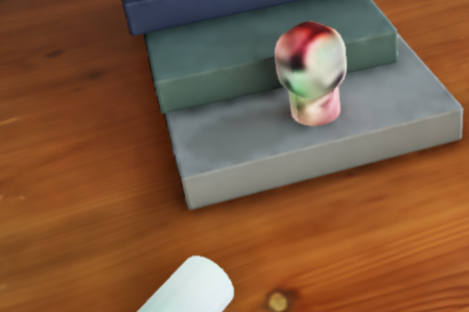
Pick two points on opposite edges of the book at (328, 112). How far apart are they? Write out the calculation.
True size ≈ 17.1 cm
Opposite edges: (173, 153), (442, 83)
Apparent size = √((442 - 173)² + (153 - 83)²) = 278 px
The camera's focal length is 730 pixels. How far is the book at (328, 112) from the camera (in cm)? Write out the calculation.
Distance = focal length · true size / apparent size = 730 · 17.1 / 278 = 44.9 cm
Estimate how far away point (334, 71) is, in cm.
41.4
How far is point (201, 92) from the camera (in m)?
0.452
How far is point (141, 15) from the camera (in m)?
0.482
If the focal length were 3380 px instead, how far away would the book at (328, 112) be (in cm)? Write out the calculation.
Distance = focal length · true size / apparent size = 3380 · 17.1 / 278 = 207.9 cm
